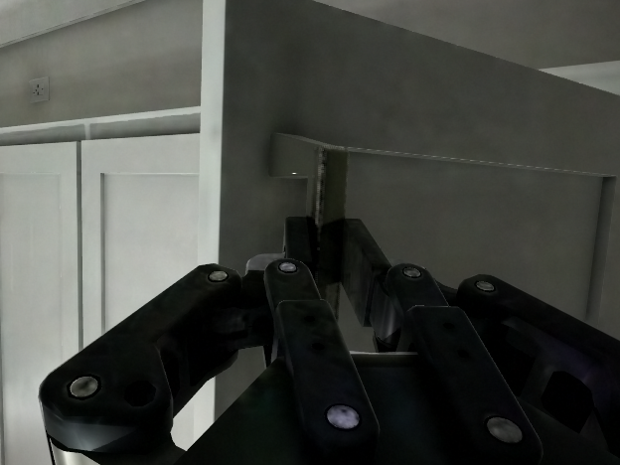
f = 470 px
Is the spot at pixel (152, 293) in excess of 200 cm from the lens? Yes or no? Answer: No
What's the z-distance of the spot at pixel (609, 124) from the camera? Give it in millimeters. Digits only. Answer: 355
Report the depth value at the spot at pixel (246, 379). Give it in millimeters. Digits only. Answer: 186
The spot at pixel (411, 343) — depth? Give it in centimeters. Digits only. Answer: 10.7
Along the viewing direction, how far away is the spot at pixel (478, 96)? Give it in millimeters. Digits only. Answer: 260
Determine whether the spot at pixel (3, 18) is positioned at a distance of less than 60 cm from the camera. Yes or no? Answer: No
